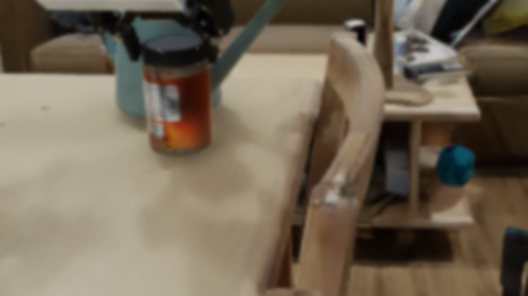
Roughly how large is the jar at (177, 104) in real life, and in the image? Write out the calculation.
Actual size ≈ 10.5 cm
Edge pixels: (175, 67), (181, 156)
Size in pixels = √((181 - 175)² + (156 - 67)²) = 89 px
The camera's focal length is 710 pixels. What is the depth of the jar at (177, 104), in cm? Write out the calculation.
Distance = focal length · actual size / size in pixels = 710 · 10.5 / 89 = 83.8 cm
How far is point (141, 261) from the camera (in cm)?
61.4
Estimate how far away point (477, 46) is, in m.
2.392
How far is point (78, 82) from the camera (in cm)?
107.7
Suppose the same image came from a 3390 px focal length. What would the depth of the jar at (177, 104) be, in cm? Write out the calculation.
Distance = focal length · actual size / size in pixels = 3390 · 10.5 / 89 = 399.9 cm
